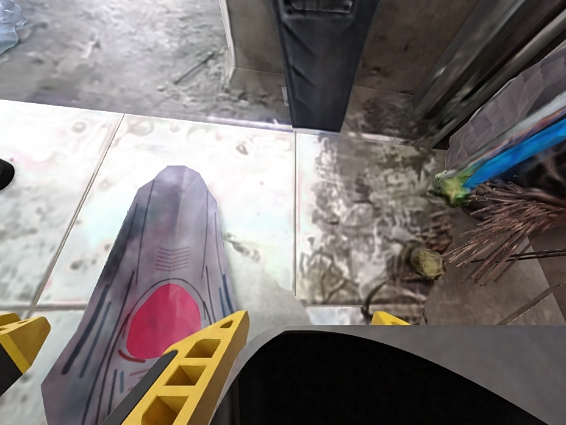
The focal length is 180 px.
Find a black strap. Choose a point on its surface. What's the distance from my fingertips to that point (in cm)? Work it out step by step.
Where the fingertips would meet: at (310, 316), depth ≈ 10.8 cm
Black strap: at (2, 174), depth ≈ 33.0 cm
Forward = object depth - fingertip depth = 33.0 - 10.8 = 22.2 cm
Right of the fingertips ≈ -54.1 cm
Down from the fingertips ≈ -13.5 cm
Straight-line distance = √(forward² + right² + down²) = √(22.2² + (-54.1)² + (-13.5)²) = 60.0 cm
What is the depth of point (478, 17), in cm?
49.9
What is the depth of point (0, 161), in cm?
33.6
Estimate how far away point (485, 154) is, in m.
0.322
